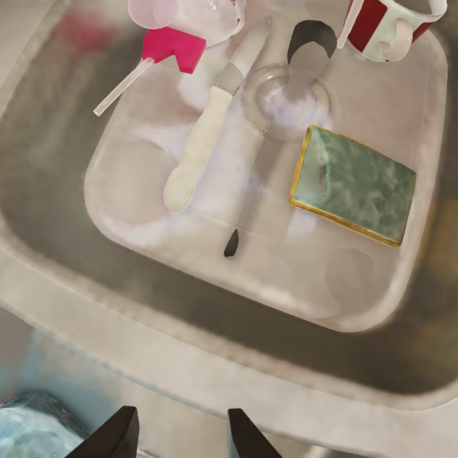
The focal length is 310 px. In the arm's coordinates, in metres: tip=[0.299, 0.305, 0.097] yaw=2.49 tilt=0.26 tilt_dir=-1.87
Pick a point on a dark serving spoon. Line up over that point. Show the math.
Dark serving spoon: pixel (308, 31)
Spot straight below the gripper: (198, 367)
Error right in the picture ≈ 0.098 m
Error up in the picture ≈ 0.271 m
Picture right, in the arm's axes = (cos(yaw), sin(yaw)) = (cos(2.49), sin(2.49)) = (-0.795, 0.606)
Picture up, in the arm's axes = (-sin(yaw), cos(yaw)) = (-0.606, -0.795)
Move = error right × picture right + error up × picture up = 0.098 × (-0.795, 0.606) + 0.271 × (-0.606, -0.795) = (-0.242, -0.156) m
Target = tip + move = (0.299, 0.305) + (-0.242, -0.156) = (0.057, 0.149) m
Length of the move = √((-0.242)² + (-0.156)²) = 0.288 m
Lined up before moving (within 0.02 m)? 0.288 ≥ 0.02, so no
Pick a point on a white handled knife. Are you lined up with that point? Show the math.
White handled knife: pixel (230, 81)
Spot straight below the gripper: (198, 367)
Error right in the picture ≈ 0.016 m
Error up in the picture ≈ 0.207 m
Picture right, in the arm's axes = (cos(yaw), sin(yaw)) = (cos(2.49), sin(2.49)) = (-0.795, 0.606)
Picture up, in the arm's axes = (-sin(yaw), cos(yaw)) = (-0.606, -0.795)
Move = error right × picture right + error up × picture up = 0.016 × (-0.795, 0.606) + 0.207 × (-0.606, -0.795) = (-0.138, -0.155) m
Target = tip + move = (0.299, 0.305) + (-0.138, -0.155) = (0.161, 0.150) m
Length of the move = √((-0.138)² + (-0.155)²) = 0.208 m
Lined up (within 0.02 m)? 0.208 ≥ 0.02, so no
